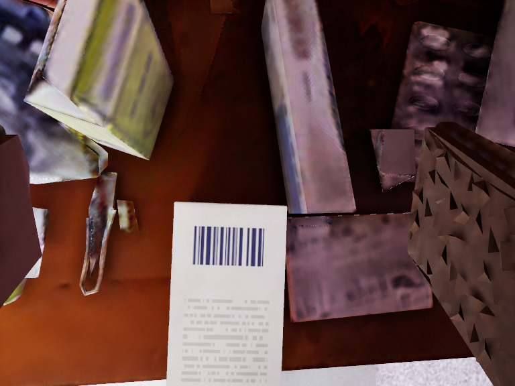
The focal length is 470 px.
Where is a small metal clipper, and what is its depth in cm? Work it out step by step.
Pixel: (102, 210)
Endpoints: (86, 295), (108, 172)
Size in pixels = √((108 - 86)² + (295 - 172)²) = 125 px
Physical size ≈ 6.6 cm
Distance from the camera = focal length · physical size / size in pixels = 470 · 6.6 / 125 = 24.8 cm
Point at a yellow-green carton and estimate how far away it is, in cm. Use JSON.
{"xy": [115, 106], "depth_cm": 16.5}
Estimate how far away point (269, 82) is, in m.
0.259
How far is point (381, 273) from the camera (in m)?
0.257
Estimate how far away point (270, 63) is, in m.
0.244
